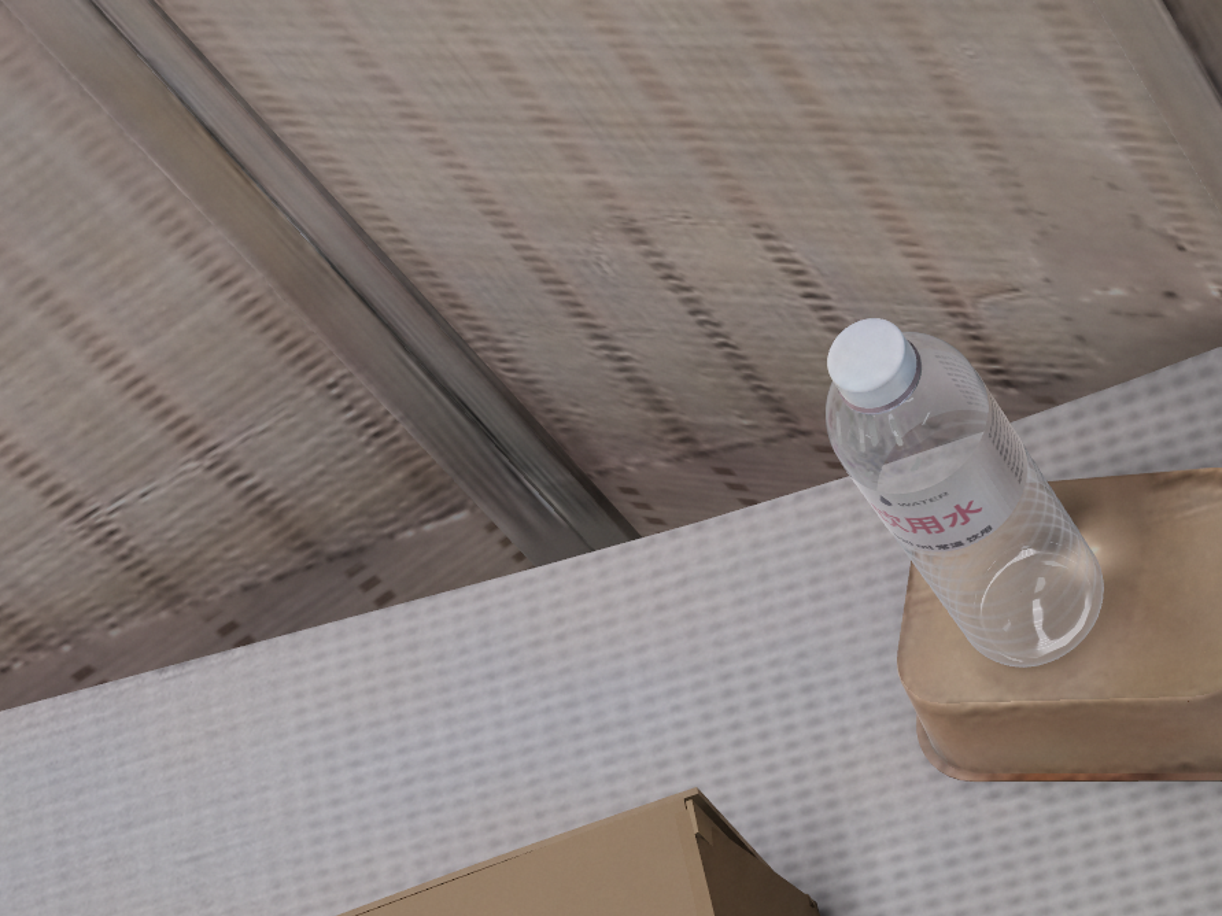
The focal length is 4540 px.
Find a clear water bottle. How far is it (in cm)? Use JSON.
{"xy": [996, 567], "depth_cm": 171.0}
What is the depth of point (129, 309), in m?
2.063
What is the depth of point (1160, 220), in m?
1.823
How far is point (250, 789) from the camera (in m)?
1.986
